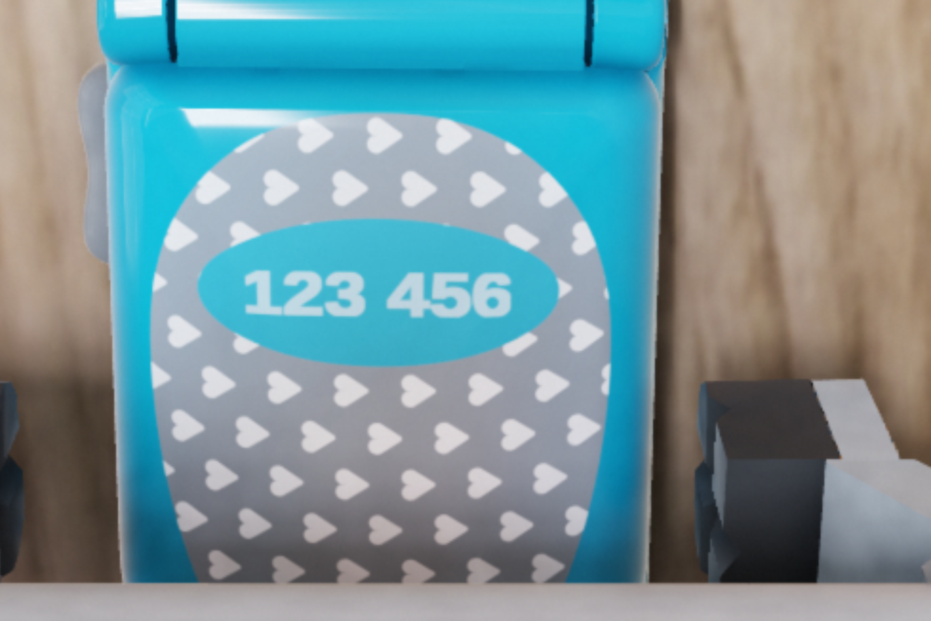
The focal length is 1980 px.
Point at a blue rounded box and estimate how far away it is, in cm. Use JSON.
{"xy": [379, 159], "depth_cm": 16.9}
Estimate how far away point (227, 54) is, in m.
0.171
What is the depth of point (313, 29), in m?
0.170
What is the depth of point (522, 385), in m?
0.174
